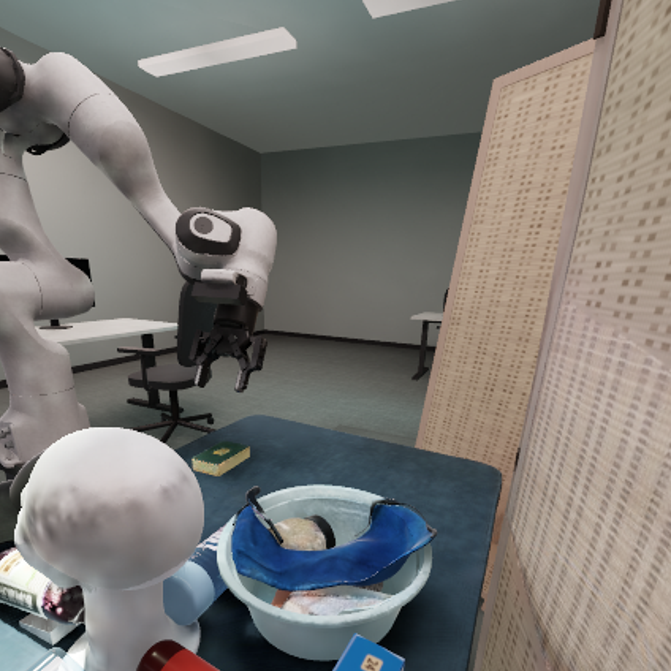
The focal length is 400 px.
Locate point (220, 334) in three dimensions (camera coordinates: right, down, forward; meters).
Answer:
(-0.206, 0.012, 0.737)

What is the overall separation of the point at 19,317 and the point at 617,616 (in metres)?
1.016

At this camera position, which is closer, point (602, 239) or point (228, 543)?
point (228, 543)

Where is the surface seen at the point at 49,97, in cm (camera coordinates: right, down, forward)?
(-46.5, -36.9, 73.8)

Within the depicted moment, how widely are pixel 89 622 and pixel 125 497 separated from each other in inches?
6.68

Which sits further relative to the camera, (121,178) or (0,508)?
(121,178)

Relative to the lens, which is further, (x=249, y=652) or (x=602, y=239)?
(x=602, y=239)

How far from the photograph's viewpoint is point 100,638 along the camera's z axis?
0.341 m

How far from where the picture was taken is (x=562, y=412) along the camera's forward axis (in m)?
0.585

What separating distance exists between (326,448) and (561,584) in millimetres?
554

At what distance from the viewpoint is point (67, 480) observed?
304 millimetres

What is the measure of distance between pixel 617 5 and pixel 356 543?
2.563 ft

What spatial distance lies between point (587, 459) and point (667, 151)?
0.357 m

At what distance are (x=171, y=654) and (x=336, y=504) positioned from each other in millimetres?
292

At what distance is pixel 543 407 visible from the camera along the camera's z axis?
2.117 feet

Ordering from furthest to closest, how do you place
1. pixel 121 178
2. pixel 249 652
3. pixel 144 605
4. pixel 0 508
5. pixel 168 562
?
pixel 121 178 > pixel 0 508 > pixel 249 652 > pixel 144 605 > pixel 168 562

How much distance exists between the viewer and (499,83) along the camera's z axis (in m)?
1.298

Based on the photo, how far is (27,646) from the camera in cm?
39.3

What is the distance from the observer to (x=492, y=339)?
4.306ft

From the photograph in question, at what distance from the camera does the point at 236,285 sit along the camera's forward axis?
2.281 ft

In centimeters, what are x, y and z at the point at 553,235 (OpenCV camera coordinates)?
(59.1, -24.8, 116.0)

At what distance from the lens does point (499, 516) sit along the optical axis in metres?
1.286

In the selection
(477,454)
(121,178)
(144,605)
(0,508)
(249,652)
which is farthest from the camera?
(477,454)
